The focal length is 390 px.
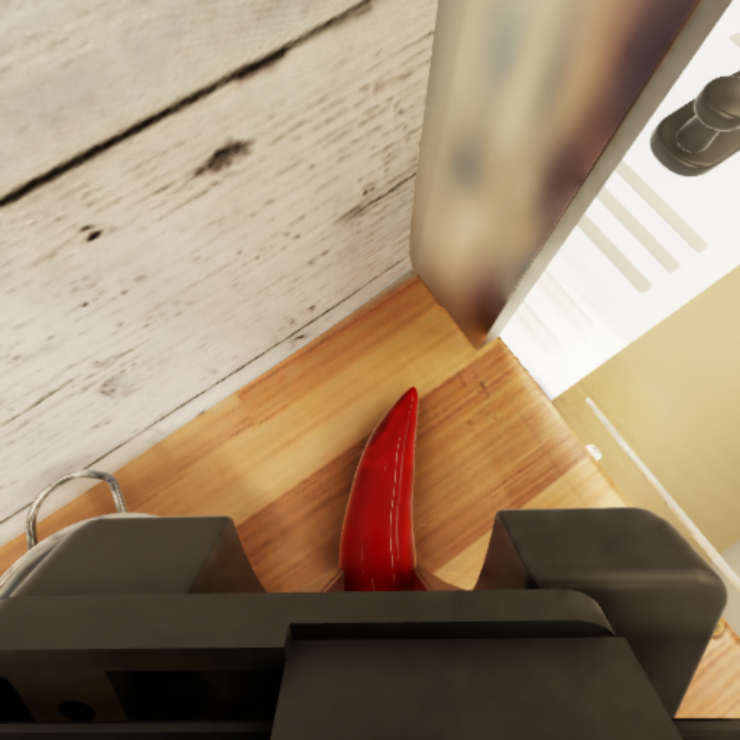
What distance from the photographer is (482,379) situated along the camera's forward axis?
0.174 meters

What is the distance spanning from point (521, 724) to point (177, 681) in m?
0.031

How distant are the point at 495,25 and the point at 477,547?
0.161 metres

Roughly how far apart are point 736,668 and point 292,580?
169 millimetres

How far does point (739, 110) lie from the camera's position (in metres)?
0.166

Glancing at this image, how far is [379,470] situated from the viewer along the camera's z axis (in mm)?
142

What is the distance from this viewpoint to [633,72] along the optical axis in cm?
6.2

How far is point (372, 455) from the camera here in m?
0.145

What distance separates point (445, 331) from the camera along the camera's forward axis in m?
0.180

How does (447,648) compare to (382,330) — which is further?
(382,330)

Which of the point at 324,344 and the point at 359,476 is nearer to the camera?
the point at 359,476

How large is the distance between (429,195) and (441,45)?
0.046 m

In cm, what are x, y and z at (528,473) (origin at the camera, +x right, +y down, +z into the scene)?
(6.6, 4.3, 16.4)

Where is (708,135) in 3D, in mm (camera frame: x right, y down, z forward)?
(155, -108, 181)

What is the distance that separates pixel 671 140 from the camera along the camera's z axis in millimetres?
192

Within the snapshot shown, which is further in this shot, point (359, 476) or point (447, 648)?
point (359, 476)

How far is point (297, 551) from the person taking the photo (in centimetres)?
15.9
